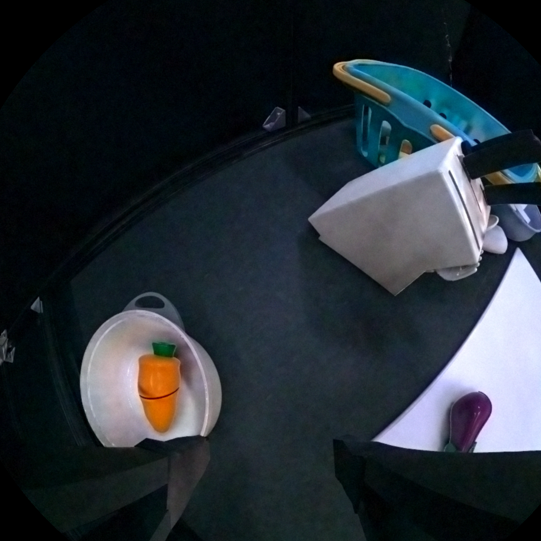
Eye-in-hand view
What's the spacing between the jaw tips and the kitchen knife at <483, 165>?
Close to 17.8 cm.
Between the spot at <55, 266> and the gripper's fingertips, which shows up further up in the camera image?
In the camera image, the spot at <55, 266> appears further up.
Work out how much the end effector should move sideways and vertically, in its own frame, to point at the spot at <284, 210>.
To line the gripper up with the spot at <284, 210> in its own frame, it should move 0.4 cm right and 15.2 cm up.
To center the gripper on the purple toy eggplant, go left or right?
right
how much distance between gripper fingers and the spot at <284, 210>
22.4 cm, roughly.
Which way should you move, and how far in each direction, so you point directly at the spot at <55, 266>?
I'd say 31.2 cm left and 9.3 cm up.
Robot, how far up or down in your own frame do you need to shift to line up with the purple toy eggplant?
It's 6.0 cm down.
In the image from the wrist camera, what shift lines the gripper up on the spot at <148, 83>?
The offset is 12.9 cm left and 26.1 cm up.
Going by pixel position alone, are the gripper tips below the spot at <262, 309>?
Yes.
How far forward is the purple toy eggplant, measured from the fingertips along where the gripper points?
5.8 cm from the fingertips.
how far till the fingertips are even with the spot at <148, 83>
It's 4.8 cm.
